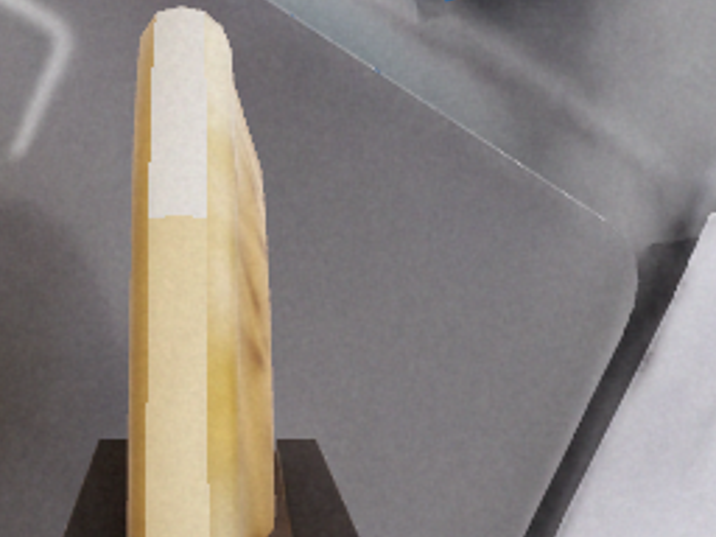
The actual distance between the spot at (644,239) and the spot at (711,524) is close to 6 cm.
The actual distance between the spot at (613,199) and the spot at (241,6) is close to 10 cm.
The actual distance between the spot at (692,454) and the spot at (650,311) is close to 3 cm.
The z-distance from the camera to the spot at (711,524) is 33 cm.
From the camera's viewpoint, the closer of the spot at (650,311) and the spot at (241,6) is the spot at (241,6).
